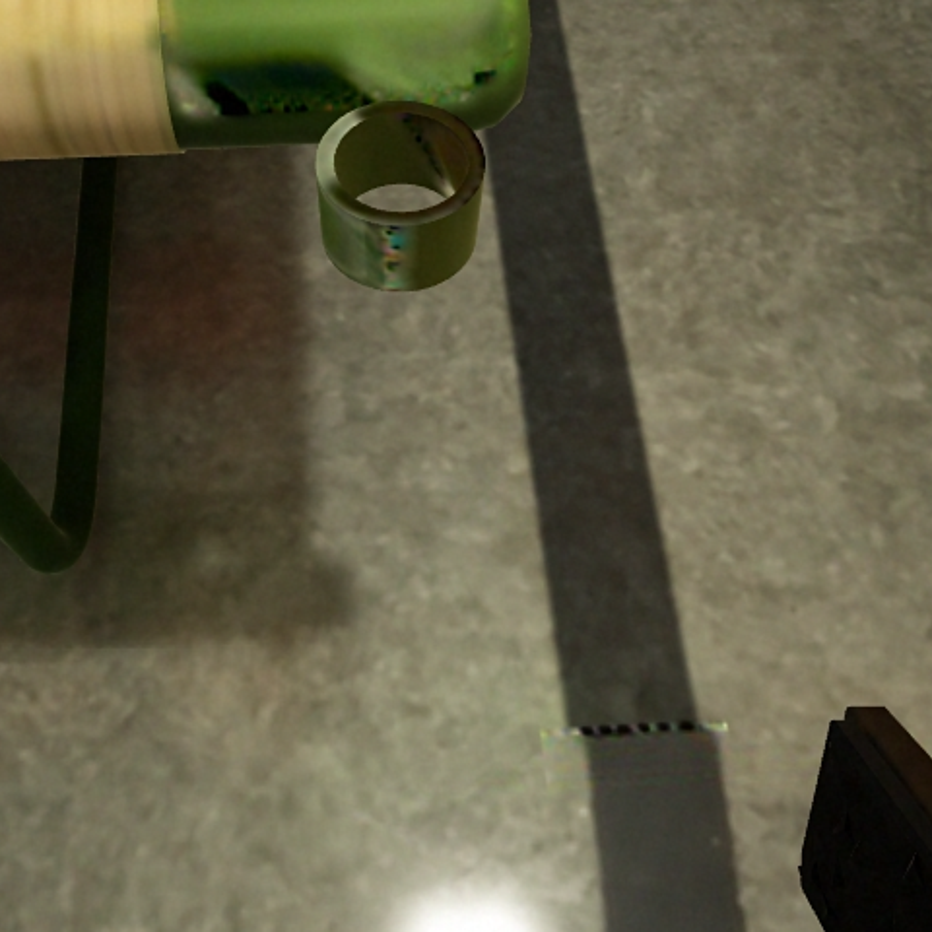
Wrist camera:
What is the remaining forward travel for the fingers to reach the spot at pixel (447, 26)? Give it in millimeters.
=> Around 169 mm forward.
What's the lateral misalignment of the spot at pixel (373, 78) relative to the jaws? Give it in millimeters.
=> My estimate is 4 mm to the right.
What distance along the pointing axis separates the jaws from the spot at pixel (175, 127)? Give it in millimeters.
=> About 173 mm along the axis.
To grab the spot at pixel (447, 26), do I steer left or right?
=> Right.
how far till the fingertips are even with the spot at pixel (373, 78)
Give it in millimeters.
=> 169 mm along the approach axis.
